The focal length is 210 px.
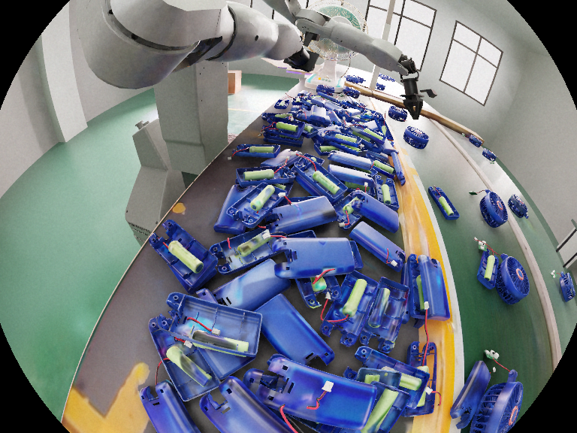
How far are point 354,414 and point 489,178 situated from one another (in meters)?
0.933

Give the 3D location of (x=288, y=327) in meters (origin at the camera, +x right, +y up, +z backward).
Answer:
(0.000, -0.108, -0.187)

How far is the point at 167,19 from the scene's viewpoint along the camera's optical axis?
9.5 centimetres

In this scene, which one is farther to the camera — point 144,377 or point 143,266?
point 143,266

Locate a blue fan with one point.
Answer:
[510,288]

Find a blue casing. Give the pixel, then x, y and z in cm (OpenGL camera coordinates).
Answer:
(173, 419), at (-9.9, -17.5, -10.2)

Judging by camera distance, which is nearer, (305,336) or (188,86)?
(305,336)

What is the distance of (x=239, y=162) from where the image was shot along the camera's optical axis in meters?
0.393

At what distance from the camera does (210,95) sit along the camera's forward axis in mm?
500

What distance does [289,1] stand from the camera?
1.689ft

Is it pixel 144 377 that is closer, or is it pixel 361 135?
pixel 144 377

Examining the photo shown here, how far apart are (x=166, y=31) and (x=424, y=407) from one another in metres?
0.444

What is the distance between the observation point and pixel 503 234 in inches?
13.35

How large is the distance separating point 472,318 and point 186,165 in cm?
80.0

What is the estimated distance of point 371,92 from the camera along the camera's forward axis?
0.983 meters

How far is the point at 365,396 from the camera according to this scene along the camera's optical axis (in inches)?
4.48

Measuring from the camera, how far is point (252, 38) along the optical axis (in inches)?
8.99

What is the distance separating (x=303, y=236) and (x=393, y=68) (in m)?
0.779

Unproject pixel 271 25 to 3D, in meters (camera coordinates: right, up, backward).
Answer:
(-0.029, 0.330, -0.260)
